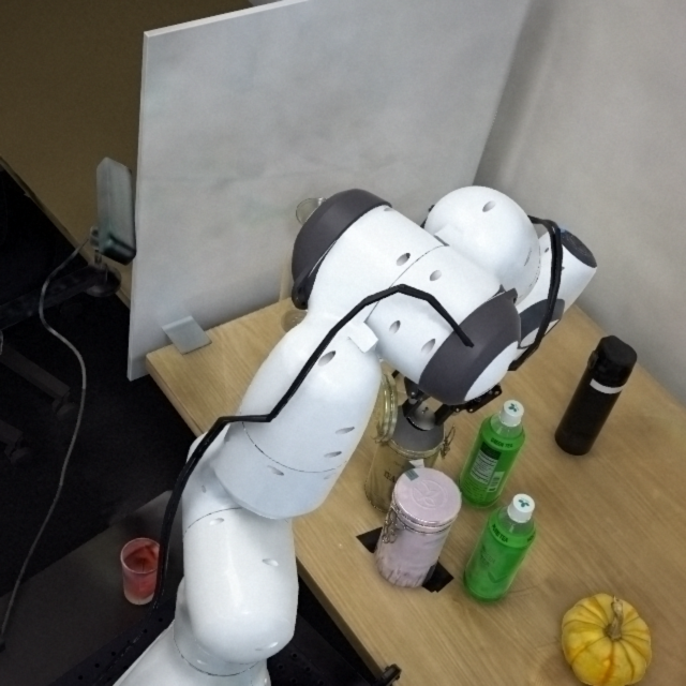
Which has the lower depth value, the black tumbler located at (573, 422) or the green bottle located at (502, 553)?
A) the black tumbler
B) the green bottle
B) the green bottle
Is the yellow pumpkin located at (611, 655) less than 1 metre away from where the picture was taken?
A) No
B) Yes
A) No
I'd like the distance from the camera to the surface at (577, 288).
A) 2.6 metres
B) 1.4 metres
B) 1.4 metres
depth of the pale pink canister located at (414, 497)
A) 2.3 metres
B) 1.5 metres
B) 1.5 metres
